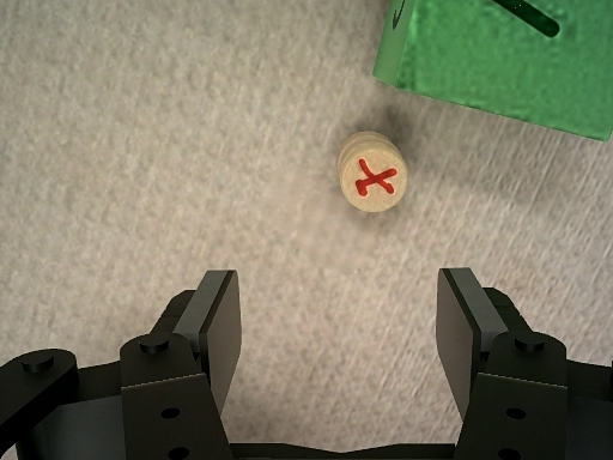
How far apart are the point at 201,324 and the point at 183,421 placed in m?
0.042

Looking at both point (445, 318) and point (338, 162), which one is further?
point (338, 162)

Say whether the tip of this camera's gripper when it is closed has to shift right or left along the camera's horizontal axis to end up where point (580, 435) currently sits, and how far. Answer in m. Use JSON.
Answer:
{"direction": "right", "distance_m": 0.037}

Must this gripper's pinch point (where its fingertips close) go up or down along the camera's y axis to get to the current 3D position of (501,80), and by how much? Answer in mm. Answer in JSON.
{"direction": "up", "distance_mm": 63}

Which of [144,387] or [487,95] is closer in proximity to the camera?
[144,387]

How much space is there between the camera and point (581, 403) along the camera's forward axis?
0.343 ft

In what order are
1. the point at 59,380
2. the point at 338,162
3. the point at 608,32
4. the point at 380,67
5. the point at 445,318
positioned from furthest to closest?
the point at 338,162, the point at 380,67, the point at 608,32, the point at 445,318, the point at 59,380

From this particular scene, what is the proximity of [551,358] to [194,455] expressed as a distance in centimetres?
6.1

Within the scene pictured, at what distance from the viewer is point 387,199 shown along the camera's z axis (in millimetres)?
234

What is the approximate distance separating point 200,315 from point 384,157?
120mm

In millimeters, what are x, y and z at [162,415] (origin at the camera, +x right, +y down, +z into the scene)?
(-19, 24, 85)

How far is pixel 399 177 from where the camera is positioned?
23.2 cm

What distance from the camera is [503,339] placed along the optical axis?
0.113m

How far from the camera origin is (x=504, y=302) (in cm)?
14.0

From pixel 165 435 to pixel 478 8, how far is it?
0.488 feet

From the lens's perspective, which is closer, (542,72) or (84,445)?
(84,445)

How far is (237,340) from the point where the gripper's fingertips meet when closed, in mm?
25

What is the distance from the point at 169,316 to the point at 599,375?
8.4 centimetres

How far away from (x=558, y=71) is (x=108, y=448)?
154 mm

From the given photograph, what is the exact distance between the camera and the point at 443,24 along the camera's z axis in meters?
0.183

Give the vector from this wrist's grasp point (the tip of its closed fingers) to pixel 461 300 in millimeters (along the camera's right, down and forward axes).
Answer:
(24, -5, -22)

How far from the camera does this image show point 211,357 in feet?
0.409

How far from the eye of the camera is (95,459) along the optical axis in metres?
0.110

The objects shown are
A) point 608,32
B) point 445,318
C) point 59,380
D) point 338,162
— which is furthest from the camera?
point 338,162

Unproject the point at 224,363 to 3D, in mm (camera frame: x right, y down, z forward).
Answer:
(-18, 28, 138)

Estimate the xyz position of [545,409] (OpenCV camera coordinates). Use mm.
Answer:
(31, 23, 83)

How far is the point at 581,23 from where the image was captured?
0.182 m
